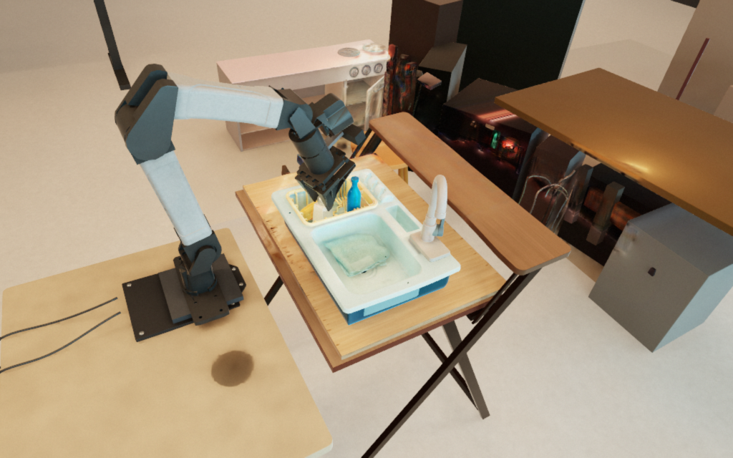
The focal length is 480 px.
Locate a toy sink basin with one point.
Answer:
(385,284)

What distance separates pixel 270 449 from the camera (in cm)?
76.4

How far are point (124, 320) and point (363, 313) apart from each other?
18.56 inches

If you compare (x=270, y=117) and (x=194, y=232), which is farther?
(x=194, y=232)

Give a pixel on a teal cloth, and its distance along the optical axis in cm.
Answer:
[353, 257], 102.1 cm

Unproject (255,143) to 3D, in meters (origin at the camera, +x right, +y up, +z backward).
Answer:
(-0.657, 0.508, -2.839)

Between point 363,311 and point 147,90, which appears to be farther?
point 363,311

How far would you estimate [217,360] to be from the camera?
88.2 cm

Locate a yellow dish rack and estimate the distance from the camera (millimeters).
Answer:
[366, 196], 1109 millimeters

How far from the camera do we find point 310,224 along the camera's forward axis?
1.013 m

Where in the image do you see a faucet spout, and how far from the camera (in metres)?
(429, 225), 0.958 metres

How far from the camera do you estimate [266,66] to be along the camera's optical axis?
2686 millimetres

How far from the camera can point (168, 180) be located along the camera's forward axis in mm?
795

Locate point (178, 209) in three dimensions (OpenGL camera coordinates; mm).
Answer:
(-329, 34, -837)

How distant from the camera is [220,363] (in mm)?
878

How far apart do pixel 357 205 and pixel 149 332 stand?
493 millimetres

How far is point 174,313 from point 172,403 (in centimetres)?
18.4

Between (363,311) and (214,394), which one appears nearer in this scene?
(214,394)

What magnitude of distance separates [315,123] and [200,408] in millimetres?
544

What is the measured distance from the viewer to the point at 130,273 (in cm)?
103.5

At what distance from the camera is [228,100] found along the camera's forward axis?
30.33 inches
